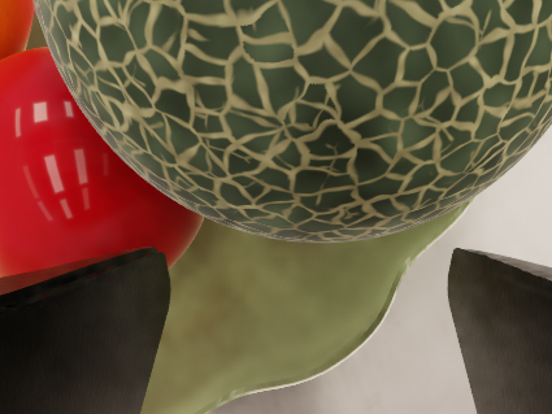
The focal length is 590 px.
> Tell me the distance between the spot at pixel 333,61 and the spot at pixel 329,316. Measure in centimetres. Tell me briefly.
roughly 9.5 centimetres
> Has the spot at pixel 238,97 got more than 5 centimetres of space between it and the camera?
Yep
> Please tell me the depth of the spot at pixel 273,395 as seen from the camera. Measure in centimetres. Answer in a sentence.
It's about 20.6 centimetres away.
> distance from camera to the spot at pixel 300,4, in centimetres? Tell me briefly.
Depth: 8.5 centimetres.
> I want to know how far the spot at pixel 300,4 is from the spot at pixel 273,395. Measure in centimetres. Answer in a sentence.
The distance is about 15.3 centimetres.
